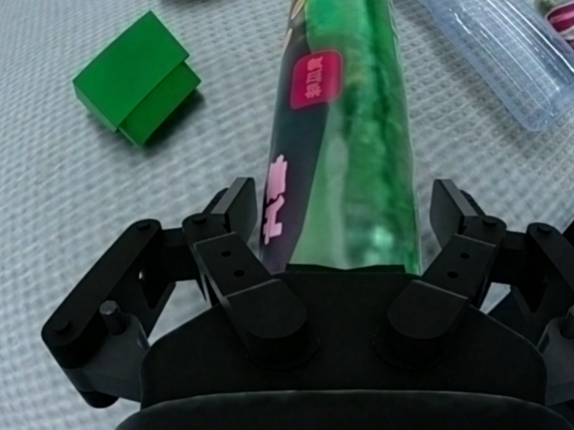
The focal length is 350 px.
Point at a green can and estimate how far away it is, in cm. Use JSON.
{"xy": [329, 179], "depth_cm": 11.4}
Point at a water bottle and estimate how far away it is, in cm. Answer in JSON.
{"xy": [512, 69], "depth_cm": 17.5}
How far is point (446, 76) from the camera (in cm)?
22.1
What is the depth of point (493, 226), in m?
0.100
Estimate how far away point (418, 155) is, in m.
0.192
